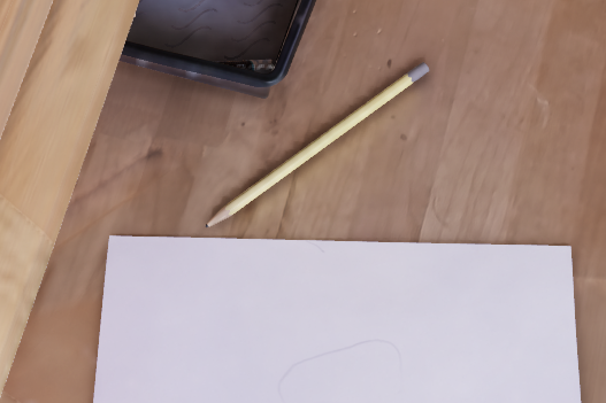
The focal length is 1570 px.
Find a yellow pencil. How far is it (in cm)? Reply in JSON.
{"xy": [282, 168], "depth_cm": 96.7}
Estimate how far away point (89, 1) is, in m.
0.606
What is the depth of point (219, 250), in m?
0.946
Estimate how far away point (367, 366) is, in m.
0.908
